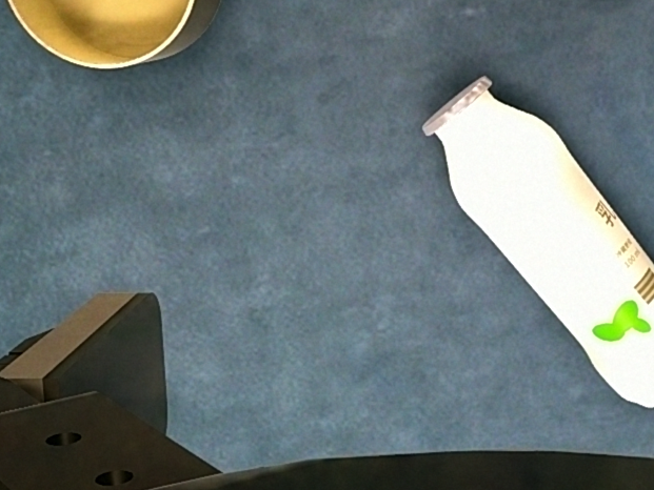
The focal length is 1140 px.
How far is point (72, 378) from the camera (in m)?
0.12
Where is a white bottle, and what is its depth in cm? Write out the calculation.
Pixel: (630, 352)
Endpoints: (530, 285), (616, 215)
Span in the image = √((616 − 530)² + (285 − 215)²) = 111 px
True span ≈ 3.5 cm
Distance = focal length × true span ÷ span in the image = 1140 × 3.5 ÷ 111 = 35.9 cm
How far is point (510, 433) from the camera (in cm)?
40.9
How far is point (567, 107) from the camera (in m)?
0.38
